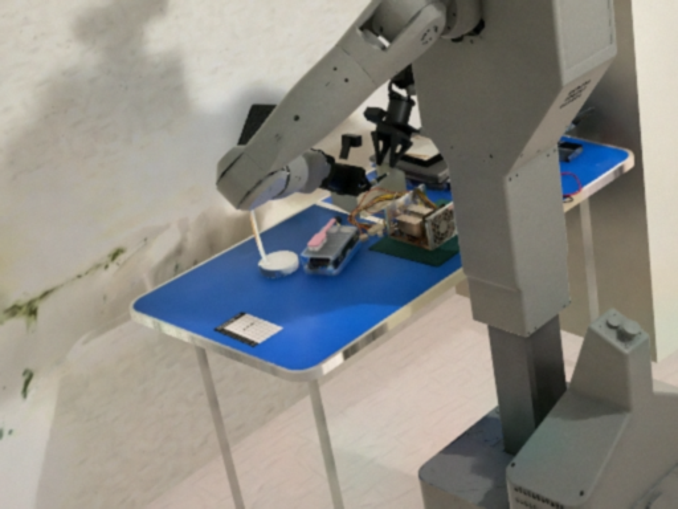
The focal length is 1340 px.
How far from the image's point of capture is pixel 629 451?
9.347ft

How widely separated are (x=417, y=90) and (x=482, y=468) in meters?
0.92

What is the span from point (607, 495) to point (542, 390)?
29.4cm

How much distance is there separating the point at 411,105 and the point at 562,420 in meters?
0.81

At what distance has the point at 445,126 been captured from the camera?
2765 millimetres

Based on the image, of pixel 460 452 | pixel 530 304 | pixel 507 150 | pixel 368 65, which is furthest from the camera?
pixel 460 452

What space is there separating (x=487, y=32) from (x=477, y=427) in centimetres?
109.4

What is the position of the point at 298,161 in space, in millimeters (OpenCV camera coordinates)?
(-81, -187, 2700)

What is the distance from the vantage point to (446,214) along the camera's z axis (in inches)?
126.23

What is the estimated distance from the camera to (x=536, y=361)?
296.8cm

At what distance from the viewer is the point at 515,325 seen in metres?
2.90

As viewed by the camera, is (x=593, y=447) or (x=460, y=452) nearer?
(x=593, y=447)

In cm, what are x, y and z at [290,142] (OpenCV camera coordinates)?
(-8.8, -20.5, 246.1)

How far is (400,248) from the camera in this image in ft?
10.52

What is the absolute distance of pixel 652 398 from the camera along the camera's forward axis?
2.87 metres

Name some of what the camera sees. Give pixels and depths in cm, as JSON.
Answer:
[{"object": "cutting mat", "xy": [419, 252], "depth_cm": 317.4}, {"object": "white desk lamp", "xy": [278, 268], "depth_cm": 318.0}]

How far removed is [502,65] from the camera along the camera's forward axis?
8.457 feet

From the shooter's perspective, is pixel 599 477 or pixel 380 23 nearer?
pixel 380 23
